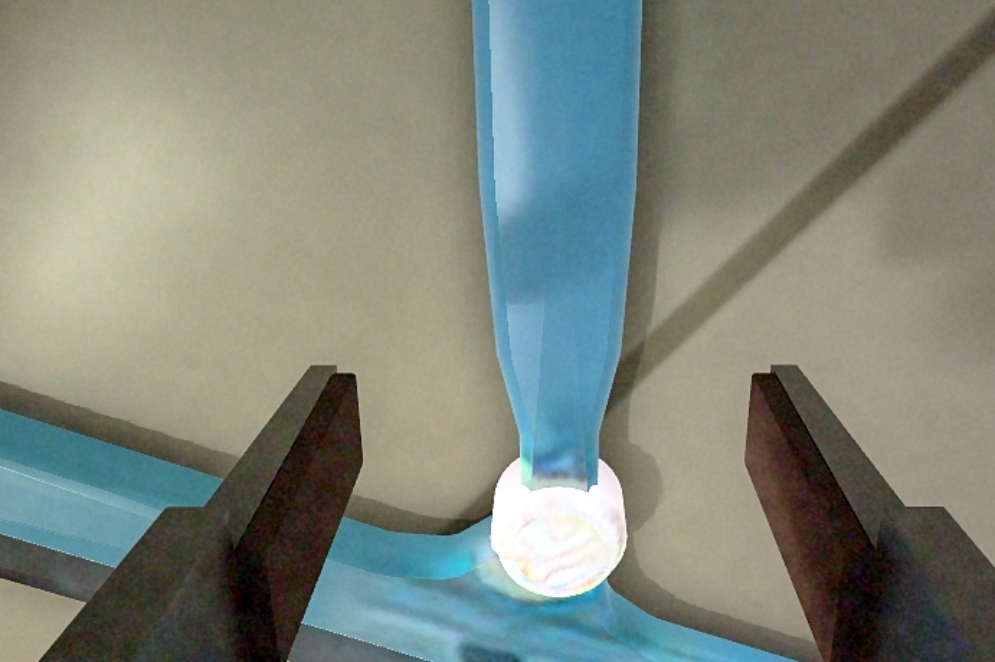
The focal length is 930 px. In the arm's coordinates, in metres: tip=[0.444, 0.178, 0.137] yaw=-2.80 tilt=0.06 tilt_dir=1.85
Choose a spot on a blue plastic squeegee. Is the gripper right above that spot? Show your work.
Blue plastic squeegee: at (416, 599)
Where the gripper would land: (554, 314)
Gap right in the picture ≈ -0.030 m
Gap up in the picture ≈ -0.066 m
Picture right, in the arm's axes = (cos(yaw), sin(yaw)) = (cos(-2.80), sin(-2.80)) = (-0.942, -0.335)
Picture up, in the arm's axes = (-sin(yaw), cos(yaw)) = (0.335, -0.942)
Move = gap right × picture right + gap up × picture up = -0.030 × (-0.942, -0.335) + (-0.066) × (0.335, -0.942) = (0.006, 0.072) m
Target = tip + move = (0.444, 0.178) + (0.006, 0.072) = (0.450, 0.250) m
Length of the move = √(0.006² + 0.072²) = 0.072 m
Lined up (within 0.02 m)? 0.072 ≥ 0.02, so no
